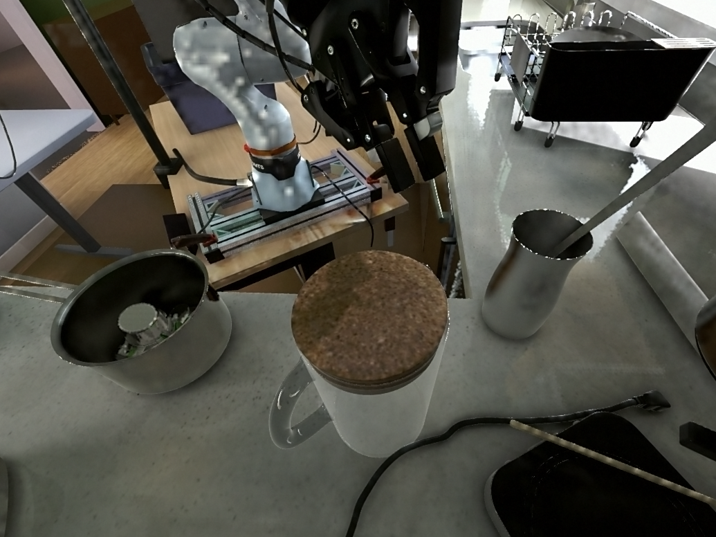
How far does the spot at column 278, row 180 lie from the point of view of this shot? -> The spot at column 278, row 180 sits about 801mm away.
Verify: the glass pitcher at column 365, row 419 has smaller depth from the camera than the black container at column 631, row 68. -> yes
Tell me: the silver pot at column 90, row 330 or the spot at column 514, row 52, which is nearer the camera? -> The silver pot at column 90, row 330 is nearer the lens.
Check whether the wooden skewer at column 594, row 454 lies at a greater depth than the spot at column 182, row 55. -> no
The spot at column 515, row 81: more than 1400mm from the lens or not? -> no
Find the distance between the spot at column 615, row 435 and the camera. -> Maybe 303mm.
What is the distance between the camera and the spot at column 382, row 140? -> 237mm.
